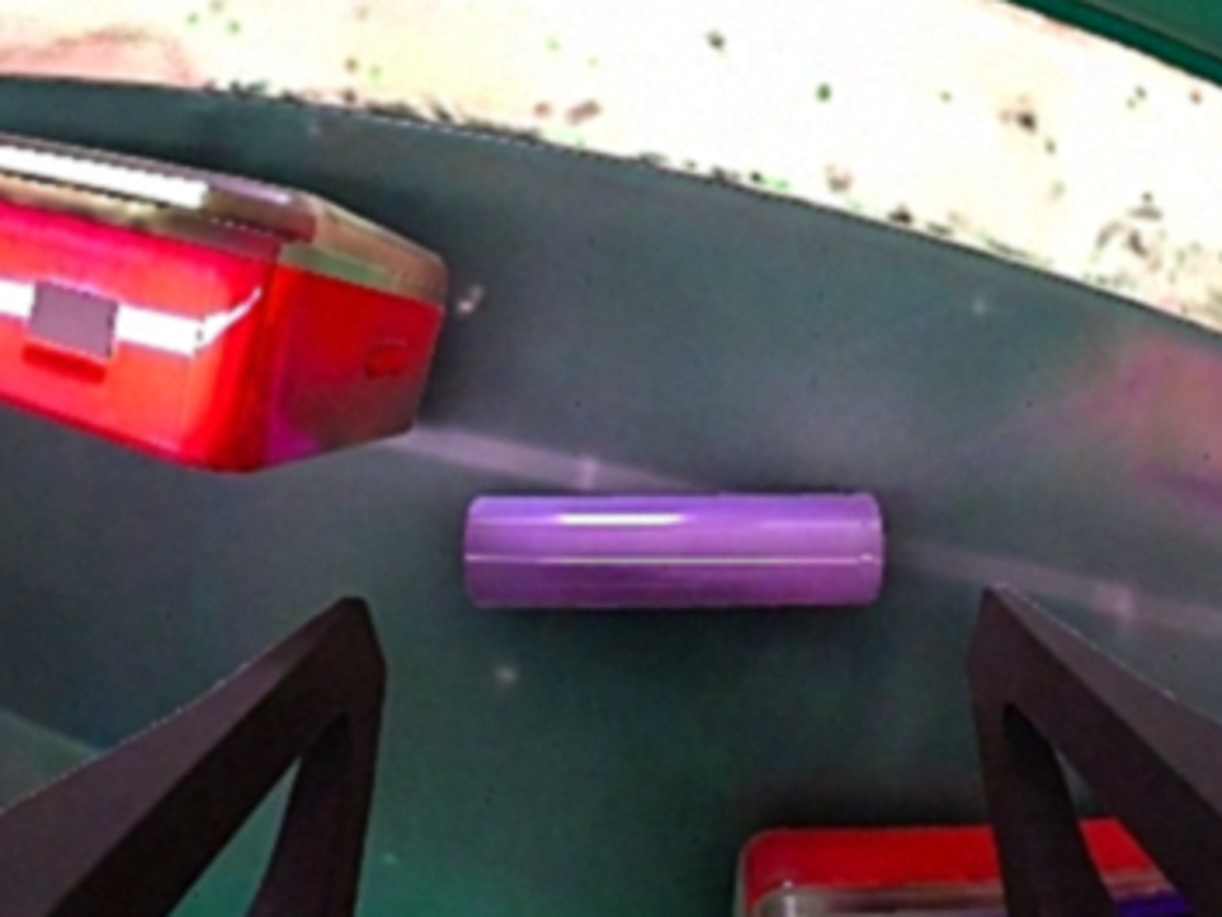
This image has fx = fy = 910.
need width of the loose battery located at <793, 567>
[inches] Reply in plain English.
Close to 0.7 in.

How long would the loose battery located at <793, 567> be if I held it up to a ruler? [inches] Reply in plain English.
2.5 in.

